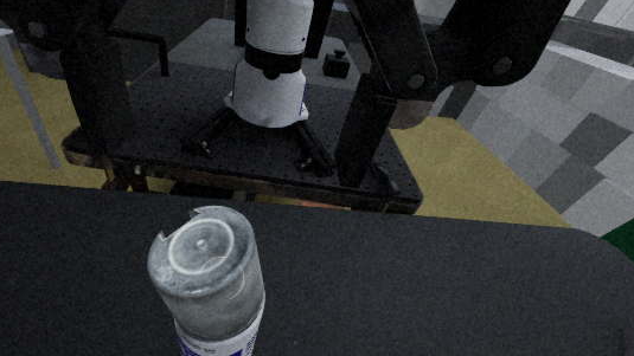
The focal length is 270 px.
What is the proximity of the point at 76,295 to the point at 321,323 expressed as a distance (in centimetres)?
28.9

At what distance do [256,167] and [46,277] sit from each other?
1.077 ft

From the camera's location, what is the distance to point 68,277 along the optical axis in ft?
0.940

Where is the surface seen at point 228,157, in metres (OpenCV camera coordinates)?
(-0.176, -0.039, 0.490)

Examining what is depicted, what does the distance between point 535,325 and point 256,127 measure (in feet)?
1.761

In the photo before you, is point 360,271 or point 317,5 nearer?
point 360,271

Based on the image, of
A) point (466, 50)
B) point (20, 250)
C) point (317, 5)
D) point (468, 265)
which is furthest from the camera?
point (317, 5)

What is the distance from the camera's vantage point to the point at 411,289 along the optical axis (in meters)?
0.423

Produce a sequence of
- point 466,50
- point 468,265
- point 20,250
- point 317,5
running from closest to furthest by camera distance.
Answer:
point 466,50 → point 20,250 → point 468,265 → point 317,5

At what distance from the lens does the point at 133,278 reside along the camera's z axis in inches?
12.23

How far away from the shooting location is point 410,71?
75 mm

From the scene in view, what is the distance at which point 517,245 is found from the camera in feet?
1.808

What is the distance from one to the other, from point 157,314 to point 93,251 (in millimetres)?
127

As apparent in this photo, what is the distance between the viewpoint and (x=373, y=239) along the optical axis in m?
0.470

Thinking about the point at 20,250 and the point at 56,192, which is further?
the point at 56,192

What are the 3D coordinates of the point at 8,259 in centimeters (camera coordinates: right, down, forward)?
(-38.3, 10.3, 27.6)

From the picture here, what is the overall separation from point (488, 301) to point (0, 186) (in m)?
0.736

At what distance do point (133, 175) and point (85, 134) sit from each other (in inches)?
20.64

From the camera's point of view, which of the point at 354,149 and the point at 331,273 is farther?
the point at 331,273

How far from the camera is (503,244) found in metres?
0.544

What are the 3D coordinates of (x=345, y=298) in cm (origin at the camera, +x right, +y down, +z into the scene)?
(2.7, 15.4, 38.1)

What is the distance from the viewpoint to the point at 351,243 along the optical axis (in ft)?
1.483

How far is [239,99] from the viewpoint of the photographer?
506 mm
